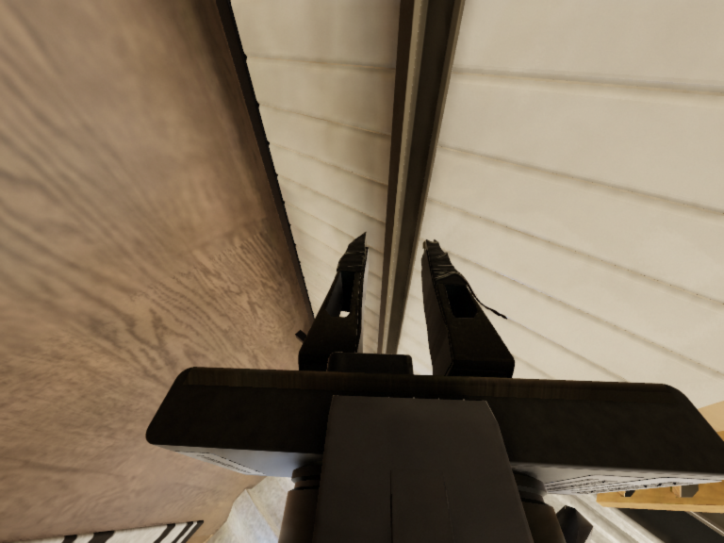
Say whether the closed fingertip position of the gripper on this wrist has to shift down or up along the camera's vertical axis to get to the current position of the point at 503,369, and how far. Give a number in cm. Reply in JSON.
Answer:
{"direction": "down", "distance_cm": 4.0}

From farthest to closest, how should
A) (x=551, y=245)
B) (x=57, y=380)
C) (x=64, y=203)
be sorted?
(x=57, y=380)
(x=64, y=203)
(x=551, y=245)

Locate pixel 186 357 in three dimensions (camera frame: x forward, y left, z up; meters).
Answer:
(0.400, 0.288, -0.141)

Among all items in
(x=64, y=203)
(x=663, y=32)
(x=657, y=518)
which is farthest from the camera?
(x=657, y=518)

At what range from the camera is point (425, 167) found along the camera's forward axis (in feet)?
0.42

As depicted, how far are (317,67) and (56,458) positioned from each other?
1.803ft

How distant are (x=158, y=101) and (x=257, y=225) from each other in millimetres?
180

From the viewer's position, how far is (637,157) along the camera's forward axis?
3.11 inches

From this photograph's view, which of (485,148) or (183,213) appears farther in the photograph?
(183,213)

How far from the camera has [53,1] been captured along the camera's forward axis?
0.579ft

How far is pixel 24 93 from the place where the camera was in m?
0.18

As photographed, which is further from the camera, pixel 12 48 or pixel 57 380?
pixel 57 380

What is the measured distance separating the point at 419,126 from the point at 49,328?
40.3 cm

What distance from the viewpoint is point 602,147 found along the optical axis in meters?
0.08

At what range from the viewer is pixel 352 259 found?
100mm

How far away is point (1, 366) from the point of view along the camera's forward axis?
241mm

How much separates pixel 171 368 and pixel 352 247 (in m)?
0.44

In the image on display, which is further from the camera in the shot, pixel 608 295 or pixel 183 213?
pixel 183 213

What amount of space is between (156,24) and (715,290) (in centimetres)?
40.3

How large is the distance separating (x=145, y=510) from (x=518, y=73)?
0.84 meters

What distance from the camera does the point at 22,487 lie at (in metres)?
0.30

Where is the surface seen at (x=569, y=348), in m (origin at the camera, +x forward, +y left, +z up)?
(0.131, -0.112, -0.041)

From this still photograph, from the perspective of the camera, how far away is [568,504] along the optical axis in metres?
0.67

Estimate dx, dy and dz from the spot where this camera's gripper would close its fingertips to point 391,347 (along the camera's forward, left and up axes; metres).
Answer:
(0.145, -0.017, -0.099)

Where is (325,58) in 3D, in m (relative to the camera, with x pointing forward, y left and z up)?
(0.132, 0.020, 0.115)

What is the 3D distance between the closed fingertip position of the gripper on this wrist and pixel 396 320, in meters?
0.12

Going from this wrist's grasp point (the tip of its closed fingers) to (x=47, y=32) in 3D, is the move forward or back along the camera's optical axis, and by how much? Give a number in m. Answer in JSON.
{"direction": "forward", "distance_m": 0.055}
